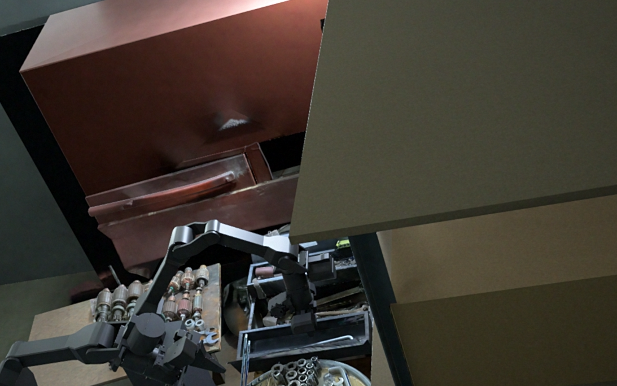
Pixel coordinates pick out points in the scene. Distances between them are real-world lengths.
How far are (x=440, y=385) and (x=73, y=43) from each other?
166.5 cm

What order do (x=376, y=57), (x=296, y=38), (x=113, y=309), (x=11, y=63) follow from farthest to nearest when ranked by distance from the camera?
(x=11, y=63)
(x=113, y=309)
(x=296, y=38)
(x=376, y=57)

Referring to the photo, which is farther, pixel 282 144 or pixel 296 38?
pixel 282 144

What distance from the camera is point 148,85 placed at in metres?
2.495

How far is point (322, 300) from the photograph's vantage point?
2387 millimetres

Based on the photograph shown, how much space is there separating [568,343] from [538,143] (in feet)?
1.140

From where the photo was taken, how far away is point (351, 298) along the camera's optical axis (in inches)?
94.59

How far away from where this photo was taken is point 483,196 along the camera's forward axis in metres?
1.024

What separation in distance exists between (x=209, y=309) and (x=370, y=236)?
4.931 ft

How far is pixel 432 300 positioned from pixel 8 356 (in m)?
0.896

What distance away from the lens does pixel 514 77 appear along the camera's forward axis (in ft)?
4.014

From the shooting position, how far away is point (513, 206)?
1007mm

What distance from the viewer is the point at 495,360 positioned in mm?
1288

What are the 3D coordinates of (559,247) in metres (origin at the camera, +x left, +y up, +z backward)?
(-0.368, -0.079, -1.238)

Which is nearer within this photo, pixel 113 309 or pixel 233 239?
pixel 233 239

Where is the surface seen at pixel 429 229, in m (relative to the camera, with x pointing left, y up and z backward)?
(-0.194, -0.058, -1.351)

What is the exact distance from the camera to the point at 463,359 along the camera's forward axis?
4.241 feet
